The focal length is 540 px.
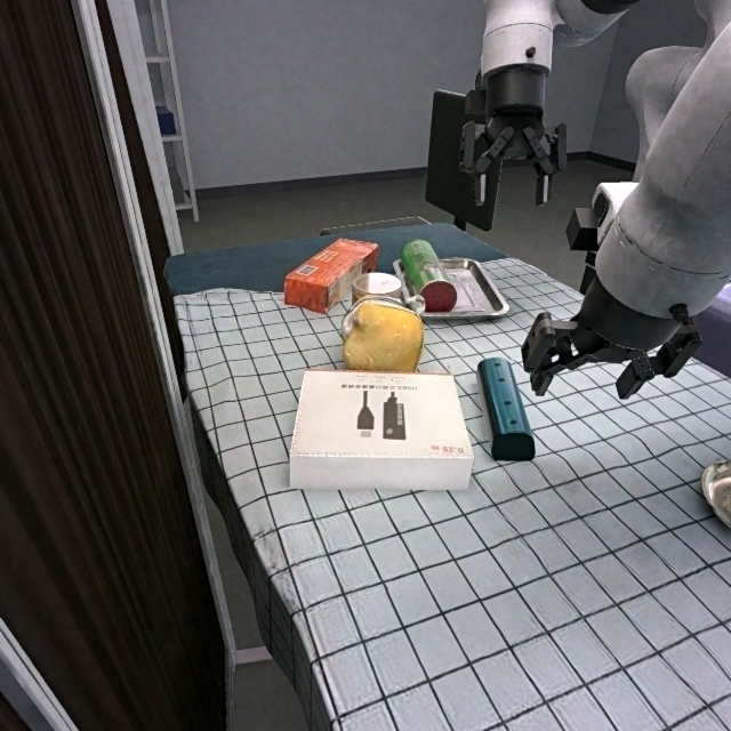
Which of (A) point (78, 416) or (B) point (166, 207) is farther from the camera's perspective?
(B) point (166, 207)

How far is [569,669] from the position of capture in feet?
1.41

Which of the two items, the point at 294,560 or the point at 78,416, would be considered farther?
the point at 294,560

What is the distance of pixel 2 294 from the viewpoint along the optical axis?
0.33 metres

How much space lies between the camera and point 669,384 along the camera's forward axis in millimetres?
775

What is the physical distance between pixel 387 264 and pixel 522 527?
71.1 cm

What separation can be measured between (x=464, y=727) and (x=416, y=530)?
182mm

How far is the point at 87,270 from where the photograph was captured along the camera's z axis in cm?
47.5

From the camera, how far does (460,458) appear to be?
1.890 feet

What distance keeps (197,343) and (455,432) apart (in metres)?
0.45

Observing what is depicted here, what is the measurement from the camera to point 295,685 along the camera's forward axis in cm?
52.9

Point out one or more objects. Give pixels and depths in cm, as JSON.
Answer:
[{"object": "dark teal block", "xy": [501, 411], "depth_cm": 64.3}, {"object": "orange food box", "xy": [356, 257], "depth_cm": 101.2}, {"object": "green can", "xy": [415, 256], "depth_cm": 100.7}, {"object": "white box", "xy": [408, 440], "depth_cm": 59.6}, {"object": "yellow plush toy", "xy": [391, 320], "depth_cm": 70.3}]

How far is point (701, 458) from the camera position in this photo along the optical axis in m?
0.64

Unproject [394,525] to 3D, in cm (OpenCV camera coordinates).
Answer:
(3.0, 16.5, 55.1)

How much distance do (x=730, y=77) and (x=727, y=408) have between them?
585 mm

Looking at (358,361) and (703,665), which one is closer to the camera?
(703,665)

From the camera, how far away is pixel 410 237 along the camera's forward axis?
128.6cm

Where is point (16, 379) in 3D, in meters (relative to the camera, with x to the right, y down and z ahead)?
(-0.214, 0.009, 0.328)
